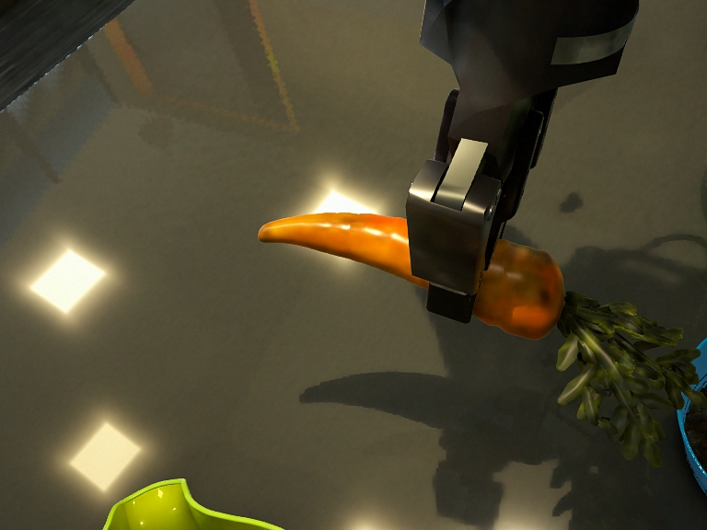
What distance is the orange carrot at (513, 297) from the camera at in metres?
About 0.322 m
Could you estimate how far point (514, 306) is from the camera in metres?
About 0.323 m
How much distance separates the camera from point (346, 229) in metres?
About 0.344 m
